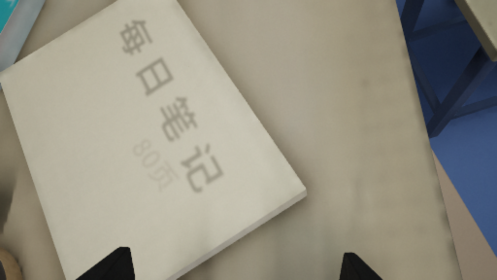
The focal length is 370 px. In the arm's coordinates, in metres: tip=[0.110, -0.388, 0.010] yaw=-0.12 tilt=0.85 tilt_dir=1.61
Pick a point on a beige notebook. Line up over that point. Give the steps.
Beige notebook: at (131, 130)
Spot straight below the gripper: (276, 271)
Error right in the picture ~ -0.089 m
Error up in the picture ~ 0.080 m
Picture right, in the arm's axes = (cos(yaw), sin(yaw)) = (cos(-0.12), sin(-0.12)) = (0.993, -0.120)
Picture up, in the arm's axes = (-sin(yaw), cos(yaw)) = (0.120, 0.993)
Move = error right * picture right + error up * picture up = -0.089 * (0.993, -0.120) + 0.080 * (0.120, 0.993) = (-0.079, 0.090) m
Goal = tip + move = (0.110, -0.388) + (-0.079, 0.090) = (0.031, -0.298) m
Length of the move = sqrt((-0.079)**2 + 0.090**2) = 0.120 m
Already lined up (within 0.02 m)? 0.120 >= 0.02, so no
